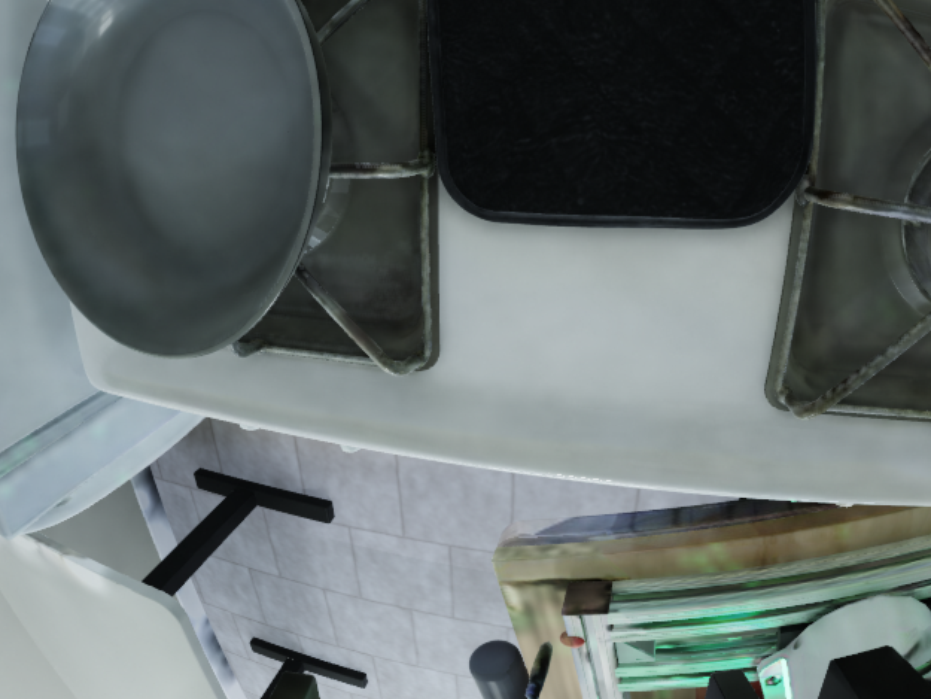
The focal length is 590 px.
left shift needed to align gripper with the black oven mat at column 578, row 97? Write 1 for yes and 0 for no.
0
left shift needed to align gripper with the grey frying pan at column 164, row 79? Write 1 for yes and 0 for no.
1
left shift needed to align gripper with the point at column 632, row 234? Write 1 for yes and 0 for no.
0
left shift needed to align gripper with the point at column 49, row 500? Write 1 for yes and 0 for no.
1
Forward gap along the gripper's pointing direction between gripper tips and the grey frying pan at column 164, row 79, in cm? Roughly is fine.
Approx. 15 centimeters.
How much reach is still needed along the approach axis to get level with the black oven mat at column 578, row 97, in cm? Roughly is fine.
14 centimeters in the pointing direction.
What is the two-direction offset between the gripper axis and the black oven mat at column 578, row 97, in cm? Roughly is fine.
Move 3 centimeters to the right and 17 centimeters up.
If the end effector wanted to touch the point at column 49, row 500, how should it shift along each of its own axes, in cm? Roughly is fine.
The hand-frame displacement from the fingertips to the point at column 49, row 500 is 37 centimeters to the left, 8 centimeters down and 24 centimeters forward.
